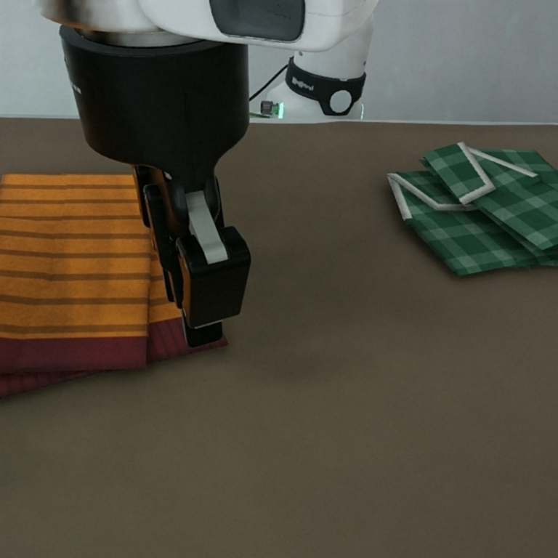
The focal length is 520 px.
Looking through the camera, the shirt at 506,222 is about 472 mm away.
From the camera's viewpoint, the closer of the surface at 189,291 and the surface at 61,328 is the surface at 189,291.
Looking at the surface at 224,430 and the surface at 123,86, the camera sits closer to the surface at 123,86.
